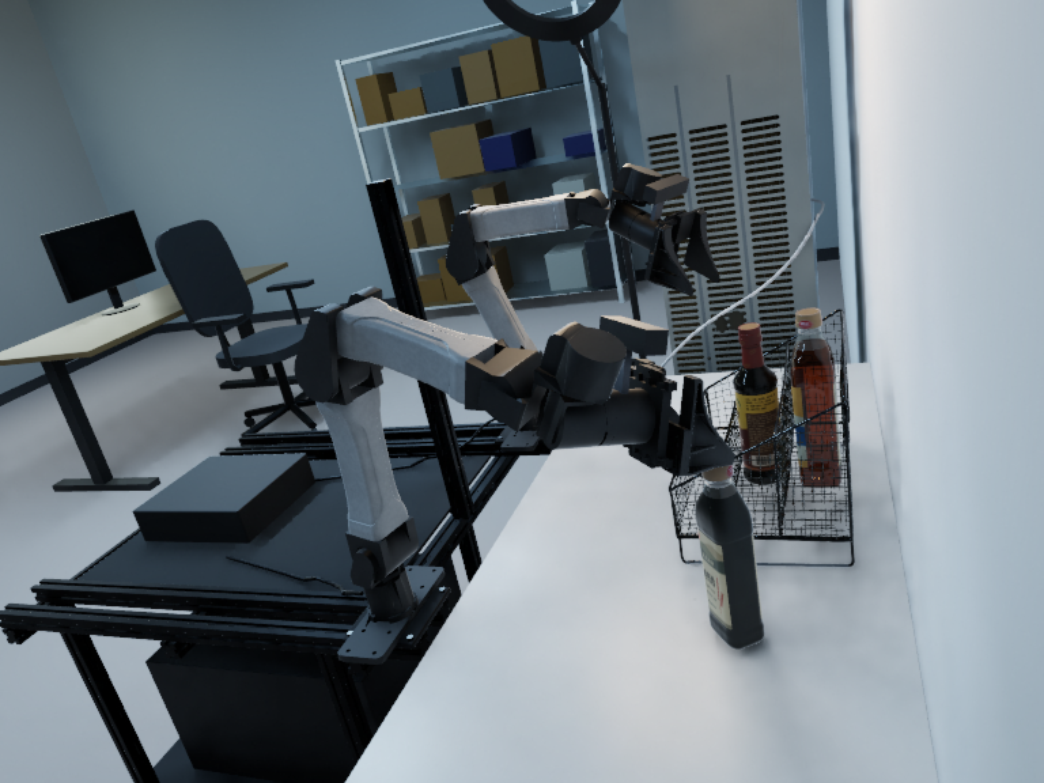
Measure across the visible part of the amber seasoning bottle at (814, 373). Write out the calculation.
Physical size: about 6.0 cm
Edges: (790, 376), (835, 372)
Size in pixels = sqrt((835 - 790)^2 + (376 - 372)^2) = 45 px
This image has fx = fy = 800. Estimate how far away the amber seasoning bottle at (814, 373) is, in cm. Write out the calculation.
Distance = focal length * physical size / size in pixels = 800 * 6.0 / 45 = 106.7 cm
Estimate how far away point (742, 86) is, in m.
1.663
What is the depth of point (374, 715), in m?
1.396
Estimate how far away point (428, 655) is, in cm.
104.9
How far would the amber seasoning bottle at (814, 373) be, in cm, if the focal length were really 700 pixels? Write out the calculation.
Distance = focal length * physical size / size in pixels = 700 * 6.0 / 45 = 93.3 cm
